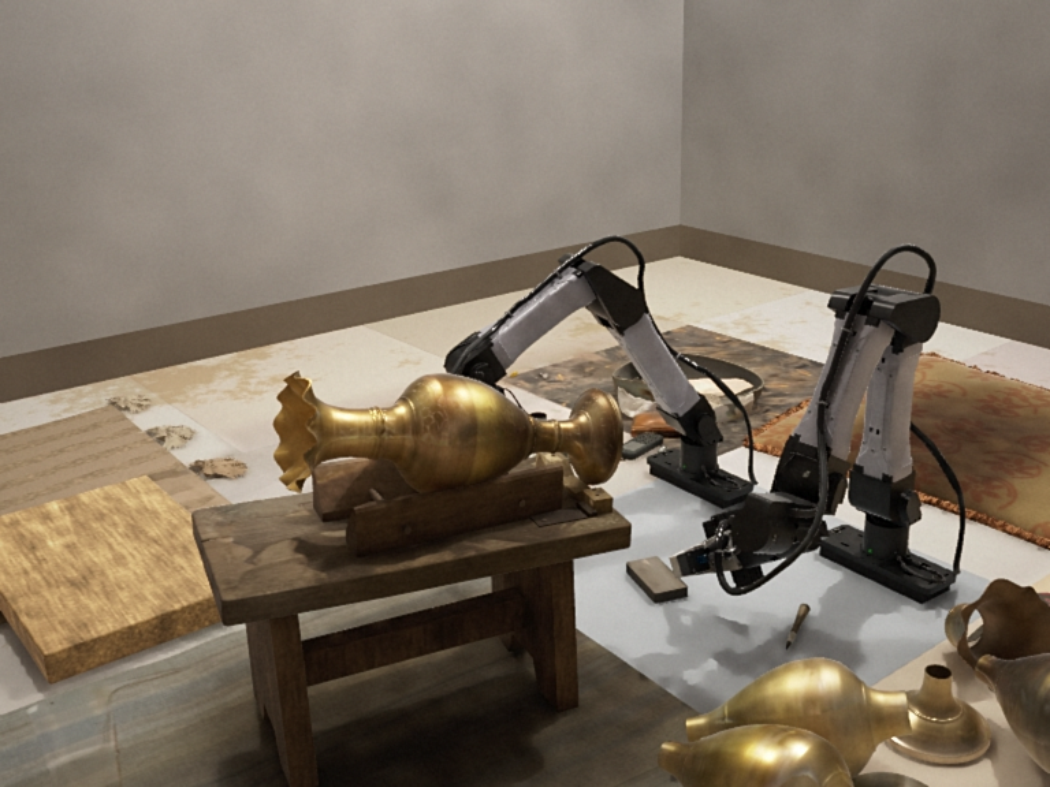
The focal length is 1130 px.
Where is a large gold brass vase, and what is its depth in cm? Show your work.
Pixel: (476, 442)
Edge pixels: (276, 431), (623, 431)
Apparent size = 623 - 276 = 347 px
Physical size ~ 39.8 cm
Depth = focal length * physical size / apparent size = 1130 * 39.8 / 347 = 129.6 cm
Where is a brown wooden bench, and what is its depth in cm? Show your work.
Pixel: (502, 536)
Edge pixels: (247, 646), (631, 530)
Apparent size = sqrt((631 - 247)**2 + (646 - 530)**2) = 401 px
Physical size ~ 45.0 cm
Depth = focal length * physical size / apparent size = 1130 * 45.0 / 401 = 126.8 cm
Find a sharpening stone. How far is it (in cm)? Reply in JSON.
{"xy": [662, 586], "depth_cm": 158.6}
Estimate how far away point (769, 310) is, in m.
2.903
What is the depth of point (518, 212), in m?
3.084
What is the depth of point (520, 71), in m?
2.966
